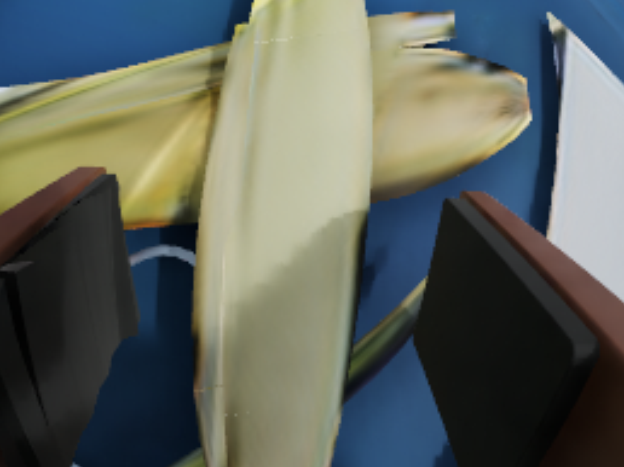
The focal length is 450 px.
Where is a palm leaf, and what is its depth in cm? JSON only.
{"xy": [252, 378], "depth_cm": 7.2}
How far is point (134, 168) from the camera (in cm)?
8.8
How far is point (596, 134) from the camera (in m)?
0.104
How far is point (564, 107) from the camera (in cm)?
10.3
